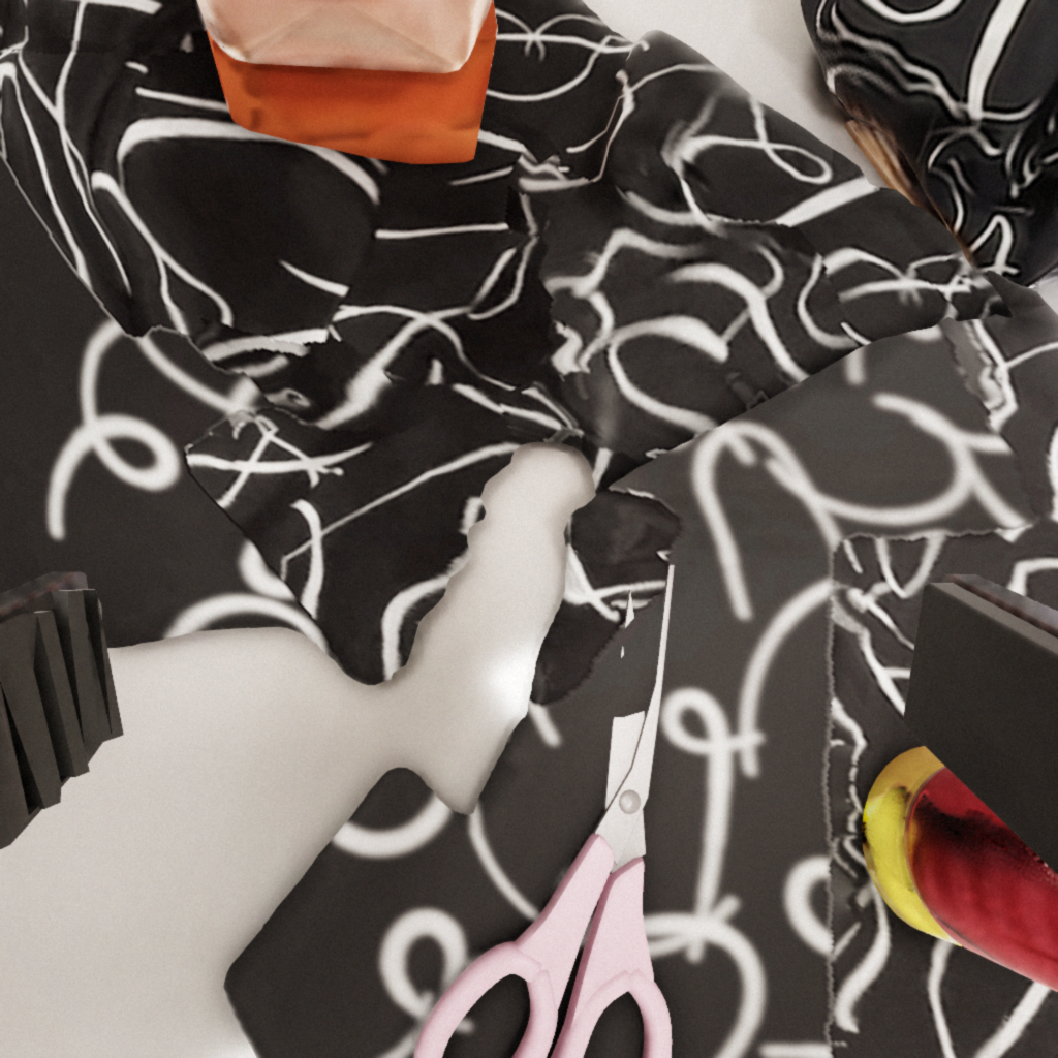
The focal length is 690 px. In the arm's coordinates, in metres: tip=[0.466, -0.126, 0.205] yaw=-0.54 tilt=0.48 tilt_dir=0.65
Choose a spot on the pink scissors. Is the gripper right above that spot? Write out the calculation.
Pink scissors: at (621, 962)
Where the gripper would land: (434, 661)
Offset right in the image ≈ 0.054 m
Offset up in the image ≈ -0.084 m
Image right, in the arm's axes = (cos(yaw), sin(yaw)) = (cos(-0.54), sin(-0.54)) = (0.858, -0.514)
Image up, in the arm's axes = (-sin(yaw), cos(yaw)) = (0.514, 0.858)
Move = offset right * image right + offset up * image up = 0.054 * (0.858, -0.514) + (-0.084) * (0.514, 0.858) = (0.003, -0.100) m
Goal = tip + move = (0.466, -0.126) + (0.003, -0.100) = (0.469, -0.226) m
Distance to move = sqrt(0.003^2 + (-0.100)^2) = 0.100 m
Lined up (within 0.02 m)? 0.100 >= 0.02, so no
